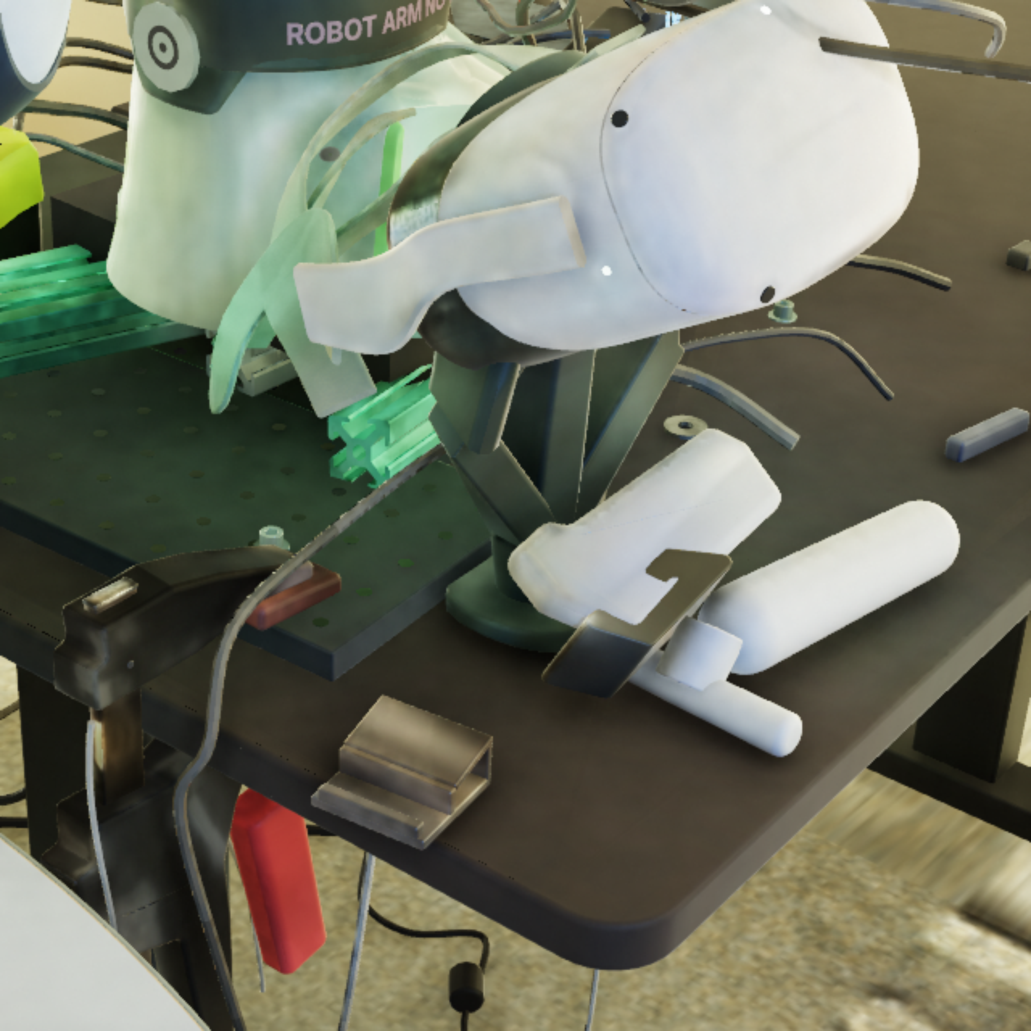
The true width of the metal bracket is 4.6 cm.
